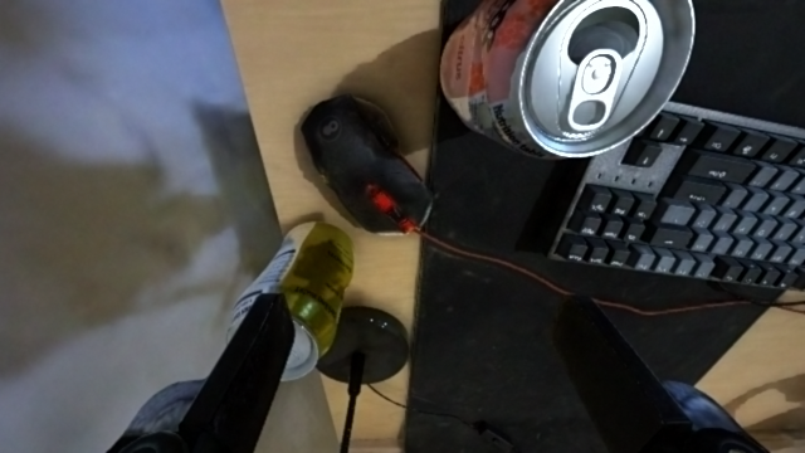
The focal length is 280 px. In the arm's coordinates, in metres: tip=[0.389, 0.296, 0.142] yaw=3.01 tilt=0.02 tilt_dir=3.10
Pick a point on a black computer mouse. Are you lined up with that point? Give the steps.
Black computer mouse: pixel (338, 149)
Going straight down, the gripper lands at: (407, 174)
Offset right in the image: about -0.046 m
Offset up in the image: about 0.022 m
Image right, in the arm's axes = (cos(yaw), sin(yaw)) = (cos(3.01), sin(3.01)) = (-0.991, 0.131)
Image up, in the arm's axes = (-sin(yaw), cos(yaw)) = (-0.131, -0.991)
Move = offset right * image right + offset up * image up = -0.046 * (-0.991, 0.131) + 0.022 * (-0.131, -0.991) = (0.043, -0.028) m
Target = tip + move = (0.389, 0.296) + (0.043, -0.028) = (0.432, 0.268) m
Length of the move = sqrt(0.043^2 + (-0.028)^2) = 0.051 m
Lined up (within 0.02 m)? 0.051 >= 0.02, so no
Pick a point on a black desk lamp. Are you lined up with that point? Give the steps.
Black desk lamp: pixel (371, 341)
Going straight down, the gripper lands at: (407, 174)
Offset right in the image: about -0.038 m
Offset up in the image: about -0.191 m
Image right, in the arm's axes = (cos(yaw), sin(yaw)) = (cos(3.01), sin(3.01)) = (-0.991, 0.131)
Image up, in the arm's axes = (-sin(yaw), cos(yaw)) = (-0.131, -0.991)
Move = offset right * image right + offset up * image up = -0.038 * (-0.991, 0.131) + (-0.191) * (-0.131, -0.991) = (0.063, 0.184) m
Target = tip + move = (0.389, 0.296) + (0.063, 0.184) = (0.452, 0.480) m
Length of the move = sqrt(0.063^2 + 0.184^2) = 0.194 m
Lined up (within 0.02 m)? 0.194 >= 0.02, so no
